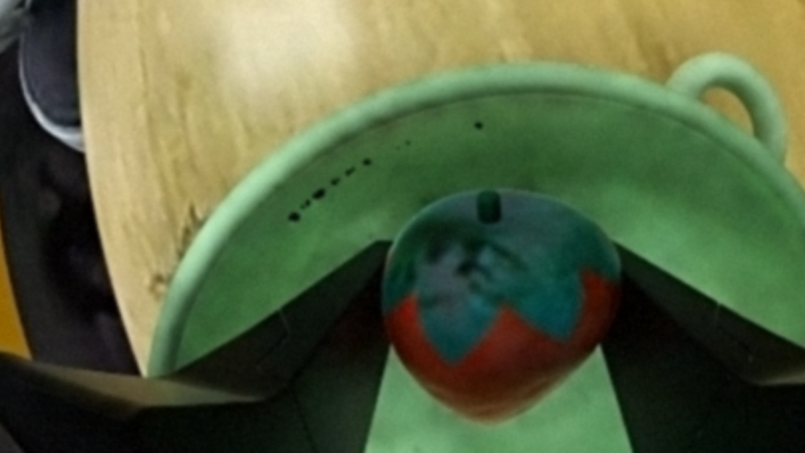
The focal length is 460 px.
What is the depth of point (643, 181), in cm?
11.0
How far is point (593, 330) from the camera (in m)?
0.070
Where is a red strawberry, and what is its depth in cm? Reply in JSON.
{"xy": [511, 334], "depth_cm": 6.4}
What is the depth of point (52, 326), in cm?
85.4
